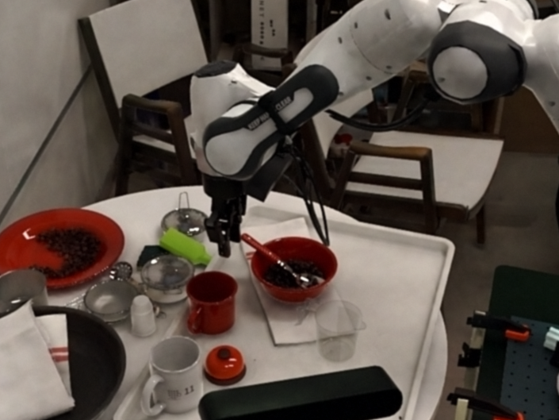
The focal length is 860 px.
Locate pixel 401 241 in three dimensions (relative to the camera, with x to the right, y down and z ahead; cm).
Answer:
(25.1, 6.5, 176.3)

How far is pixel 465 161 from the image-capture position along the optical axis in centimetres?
267.0

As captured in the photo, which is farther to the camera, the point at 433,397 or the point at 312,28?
the point at 312,28

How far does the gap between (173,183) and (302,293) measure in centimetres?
116.6

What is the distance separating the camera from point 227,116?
1.277 meters

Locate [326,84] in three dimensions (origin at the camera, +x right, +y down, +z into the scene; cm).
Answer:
(6.3, -16.9, 115.7)

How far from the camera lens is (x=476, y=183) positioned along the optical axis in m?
2.571

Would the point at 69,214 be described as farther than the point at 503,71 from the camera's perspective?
Yes

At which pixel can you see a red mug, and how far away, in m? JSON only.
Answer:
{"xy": [211, 319], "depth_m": 1.522}

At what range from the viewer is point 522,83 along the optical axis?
103.8 centimetres

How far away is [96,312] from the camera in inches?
60.83

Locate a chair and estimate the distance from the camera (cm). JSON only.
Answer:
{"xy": [170, 18], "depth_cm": 288.6}

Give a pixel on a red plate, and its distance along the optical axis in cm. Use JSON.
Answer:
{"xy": [14, 250], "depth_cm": 174.3}

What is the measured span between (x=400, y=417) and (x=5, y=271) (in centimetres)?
79.7

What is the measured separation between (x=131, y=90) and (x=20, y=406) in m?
1.596

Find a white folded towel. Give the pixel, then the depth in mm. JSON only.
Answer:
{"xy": [0, 394], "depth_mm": 1364}

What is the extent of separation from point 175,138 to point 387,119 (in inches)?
37.26

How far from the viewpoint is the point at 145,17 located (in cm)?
282.1

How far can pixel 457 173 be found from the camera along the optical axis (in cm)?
263.6

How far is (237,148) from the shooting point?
1.249 metres

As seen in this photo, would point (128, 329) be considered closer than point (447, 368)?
Yes
